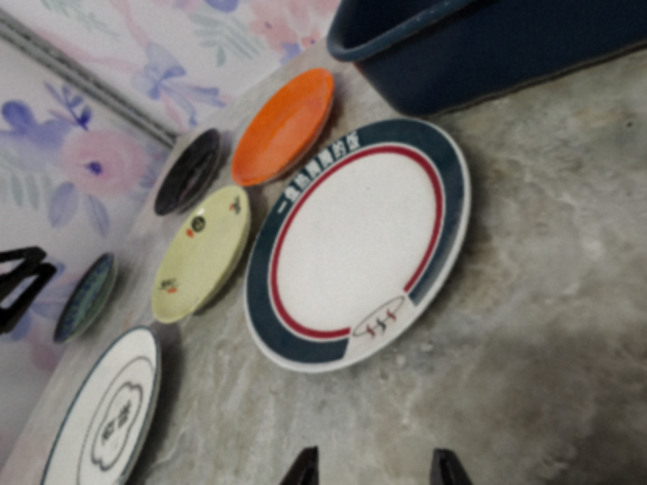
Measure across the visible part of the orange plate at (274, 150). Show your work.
Physical span ≈ 14.7 cm
Opposite edges: (237, 184), (331, 75)
Span in the image = √((331 − 237)² + (184 − 75)²) = 144 px
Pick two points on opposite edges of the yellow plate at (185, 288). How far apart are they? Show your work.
Physical span ≈ 14.7 cm
Opposite edges: (159, 320), (245, 191)
Span in the image = √((245 − 159)² + (320 − 191)²) = 155 px
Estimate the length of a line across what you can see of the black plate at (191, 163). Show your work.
Physical span ≈ 14.5 cm
Opposite edges: (162, 215), (218, 131)
Span in the image = √((218 − 162)² + (215 − 131)²) = 101 px
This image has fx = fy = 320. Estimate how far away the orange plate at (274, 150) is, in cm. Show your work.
Depth = focal length × physical span / span in the image = 320 × 14.7 / 144 = 32.7 cm
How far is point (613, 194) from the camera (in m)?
0.142
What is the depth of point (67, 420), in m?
0.332
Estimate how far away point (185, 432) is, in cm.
24.2
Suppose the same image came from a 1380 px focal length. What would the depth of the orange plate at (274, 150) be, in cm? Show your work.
Depth = focal length × physical span / span in the image = 1380 × 14.7 / 144 = 140.9 cm
